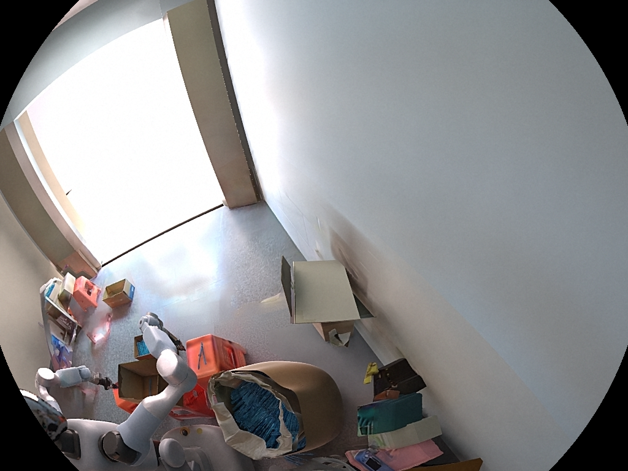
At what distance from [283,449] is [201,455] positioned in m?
0.605

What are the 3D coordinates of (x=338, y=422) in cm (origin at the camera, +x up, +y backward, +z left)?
(-90.3, -84.2, -12.0)

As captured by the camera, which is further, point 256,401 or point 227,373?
point 256,401

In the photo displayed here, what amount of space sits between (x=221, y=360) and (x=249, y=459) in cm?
63.5

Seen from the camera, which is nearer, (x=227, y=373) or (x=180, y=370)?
(x=180, y=370)

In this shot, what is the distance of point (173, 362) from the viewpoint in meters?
0.517

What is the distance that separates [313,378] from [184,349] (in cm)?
67.2

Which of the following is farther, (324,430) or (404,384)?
(404,384)

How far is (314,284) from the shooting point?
1045mm

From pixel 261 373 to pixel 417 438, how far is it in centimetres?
81.9

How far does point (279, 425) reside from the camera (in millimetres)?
748

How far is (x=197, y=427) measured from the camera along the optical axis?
2.740 feet

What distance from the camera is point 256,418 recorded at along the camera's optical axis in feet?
2.536

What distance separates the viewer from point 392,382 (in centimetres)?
80.3

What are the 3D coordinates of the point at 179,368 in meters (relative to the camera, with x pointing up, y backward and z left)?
(-0.387, -0.509, 0.392)

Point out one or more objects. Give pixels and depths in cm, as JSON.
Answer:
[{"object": "small brown carton", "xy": [114, 300], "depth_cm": 170.1}, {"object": "lined open sack", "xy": [320, 426], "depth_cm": 68.7}]

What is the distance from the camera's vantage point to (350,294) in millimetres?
987

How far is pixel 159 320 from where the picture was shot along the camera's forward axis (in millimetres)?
816
